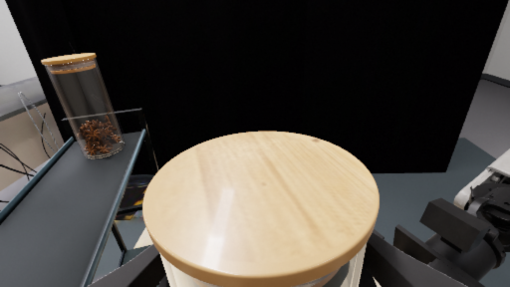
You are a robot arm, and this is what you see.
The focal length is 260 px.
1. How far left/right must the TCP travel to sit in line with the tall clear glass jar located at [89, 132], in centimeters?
26.6 left
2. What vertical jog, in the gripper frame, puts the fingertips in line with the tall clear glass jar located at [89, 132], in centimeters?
6.6 down
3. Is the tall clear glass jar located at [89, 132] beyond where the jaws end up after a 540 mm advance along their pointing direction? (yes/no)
no
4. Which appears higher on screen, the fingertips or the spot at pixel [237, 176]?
the spot at pixel [237, 176]
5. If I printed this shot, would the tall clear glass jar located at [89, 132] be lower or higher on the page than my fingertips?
higher
